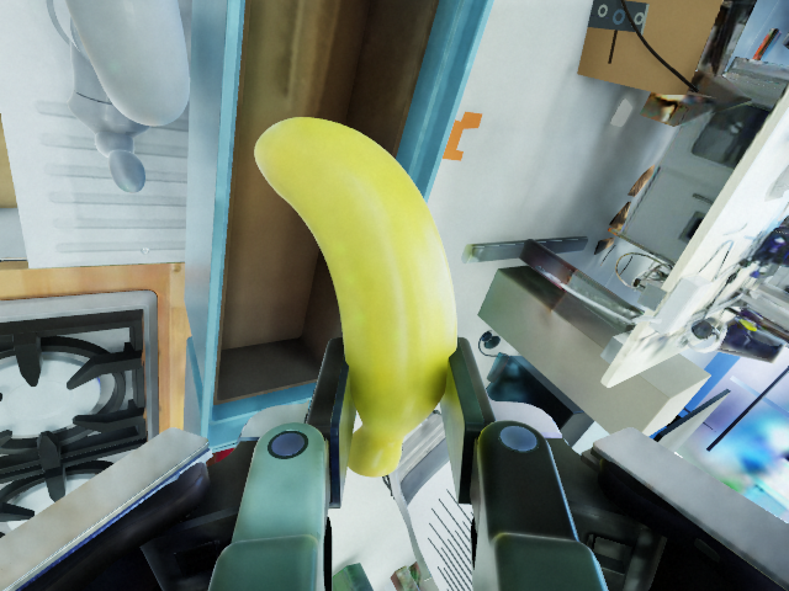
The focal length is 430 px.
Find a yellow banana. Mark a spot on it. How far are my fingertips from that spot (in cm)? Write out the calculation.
Where the fingertips would meet: at (398, 372), depth: about 11.9 cm
Yellow banana: at (364, 248), depth: about 9.0 cm
Ahead = object depth - fingertip depth = 9.0 - 11.9 = -2.9 cm
Right of the fingertips: about -0.8 cm
Down from the fingertips: about -3.1 cm
Total distance = sqrt(ahead^2 + right^2 + down^2) = sqrt((-2.9)^2 + (-0.8)^2 + (-3.1)^2) = 4.3 cm
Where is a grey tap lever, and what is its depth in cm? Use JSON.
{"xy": [109, 120], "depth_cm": 21.2}
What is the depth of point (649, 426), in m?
1.256
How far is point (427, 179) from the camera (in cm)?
20.8
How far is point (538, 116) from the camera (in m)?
1.277
